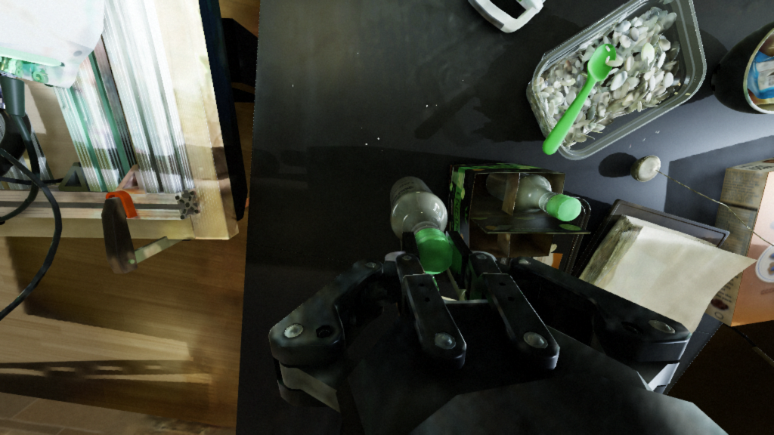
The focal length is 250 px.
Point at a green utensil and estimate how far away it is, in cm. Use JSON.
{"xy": [599, 66], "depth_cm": 32.2}
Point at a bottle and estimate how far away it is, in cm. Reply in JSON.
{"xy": [425, 206], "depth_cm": 19.9}
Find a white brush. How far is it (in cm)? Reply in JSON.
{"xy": [503, 24], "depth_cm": 32.7}
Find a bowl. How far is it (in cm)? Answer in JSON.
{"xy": [732, 74], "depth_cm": 31.5}
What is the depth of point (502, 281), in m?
0.10
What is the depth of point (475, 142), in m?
0.39
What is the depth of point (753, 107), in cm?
31.6
